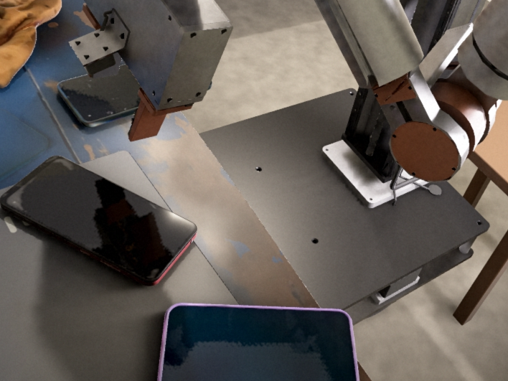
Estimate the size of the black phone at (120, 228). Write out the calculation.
Actual span: about 16.7 cm
Edges: (23, 177), (177, 258)
Span in pixels = sqrt((177 - 23)^2 + (258 - 177)^2) = 174 px
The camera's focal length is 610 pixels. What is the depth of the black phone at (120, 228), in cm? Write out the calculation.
Depth = focal length * actual span / span in pixels = 610 * 16.7 / 174 = 58.5 cm
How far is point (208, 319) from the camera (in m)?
0.51
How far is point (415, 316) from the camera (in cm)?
149.3
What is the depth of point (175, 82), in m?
0.47
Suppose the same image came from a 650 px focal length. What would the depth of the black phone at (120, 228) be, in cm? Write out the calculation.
Depth = focal length * actual span / span in pixels = 650 * 16.7 / 174 = 62.4 cm
